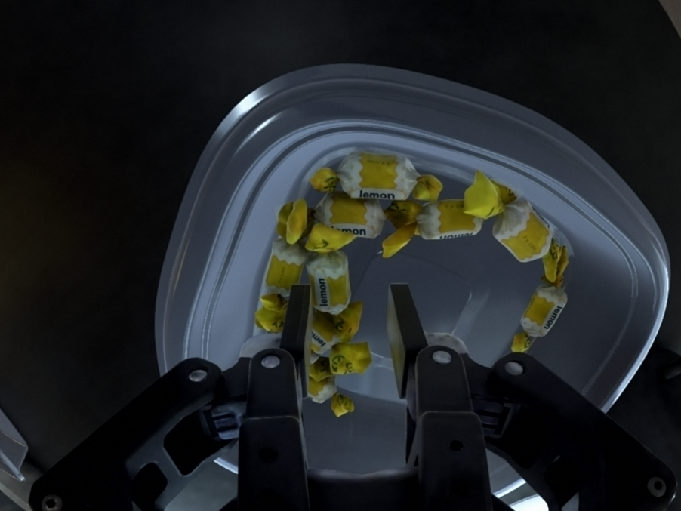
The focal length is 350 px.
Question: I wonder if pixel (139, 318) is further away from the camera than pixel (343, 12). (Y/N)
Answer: Y

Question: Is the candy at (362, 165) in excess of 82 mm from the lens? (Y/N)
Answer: Y

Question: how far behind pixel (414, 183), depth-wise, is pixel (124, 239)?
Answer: ~33 mm

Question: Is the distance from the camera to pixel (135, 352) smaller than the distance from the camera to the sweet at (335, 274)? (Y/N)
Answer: N

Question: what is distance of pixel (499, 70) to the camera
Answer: ~107 mm

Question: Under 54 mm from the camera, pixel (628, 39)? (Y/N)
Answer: N

